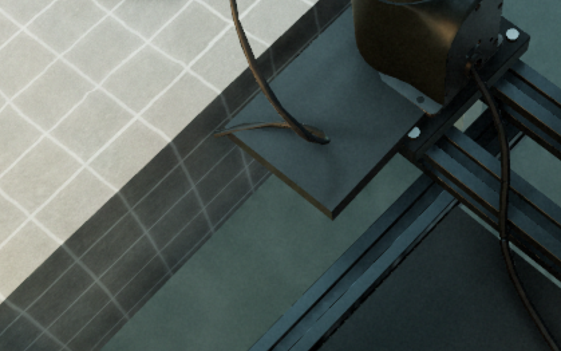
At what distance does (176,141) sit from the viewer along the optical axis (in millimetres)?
621

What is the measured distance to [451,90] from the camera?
0.589 meters

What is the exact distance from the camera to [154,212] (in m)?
0.658

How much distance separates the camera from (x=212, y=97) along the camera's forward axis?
0.628m

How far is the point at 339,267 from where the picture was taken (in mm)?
614

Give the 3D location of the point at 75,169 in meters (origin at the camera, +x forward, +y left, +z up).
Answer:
(0.615, 0.133, 0.004)

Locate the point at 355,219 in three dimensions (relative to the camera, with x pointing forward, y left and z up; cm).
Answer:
(138.7, -11.6, -6.6)

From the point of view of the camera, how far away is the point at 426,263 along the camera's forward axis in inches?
23.68

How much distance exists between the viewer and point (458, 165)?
60.4 centimetres

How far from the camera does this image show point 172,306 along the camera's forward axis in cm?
136.0

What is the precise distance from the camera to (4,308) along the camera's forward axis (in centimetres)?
58.6

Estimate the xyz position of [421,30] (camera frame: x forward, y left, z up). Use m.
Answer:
(0.545, -0.085, 0.088)
